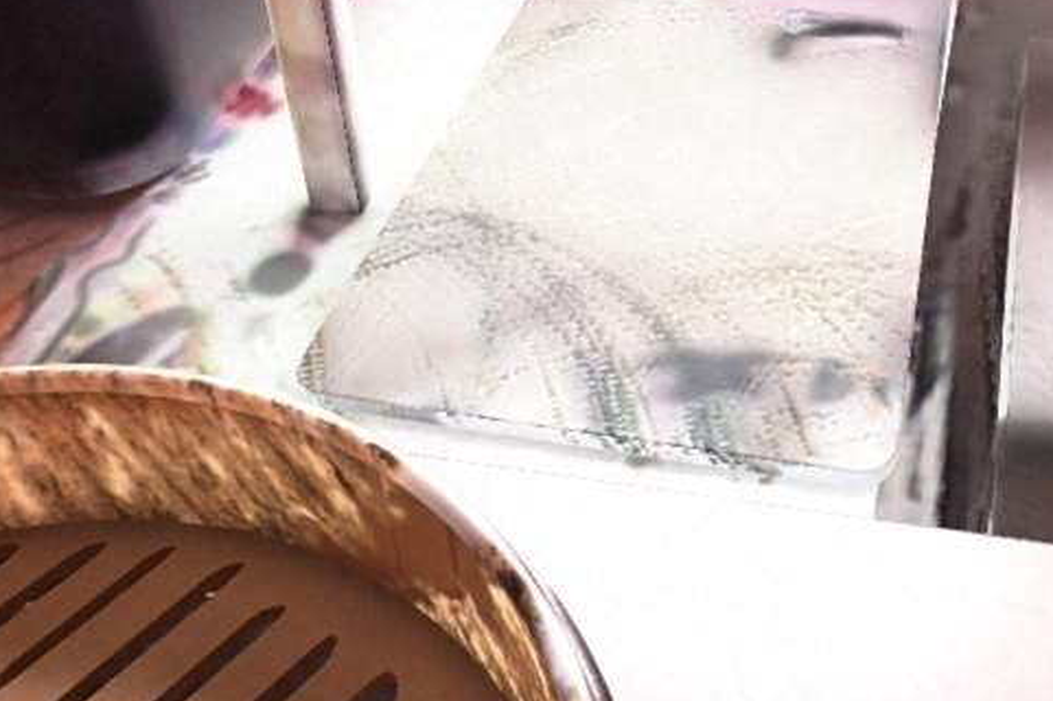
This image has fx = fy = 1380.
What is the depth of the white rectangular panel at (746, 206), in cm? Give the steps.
True size ≈ 23.0 cm
Edges: (420, 168), (923, 228)
Apparent size = sqrt((923 - 420)^2 + (228 - 168)^2) = 507 px
Depth = focal length * true size / apparent size = 1380 * 23.0 / 507 = 62.6 cm
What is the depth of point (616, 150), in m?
0.648
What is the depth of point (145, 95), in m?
0.597
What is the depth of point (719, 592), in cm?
29.9
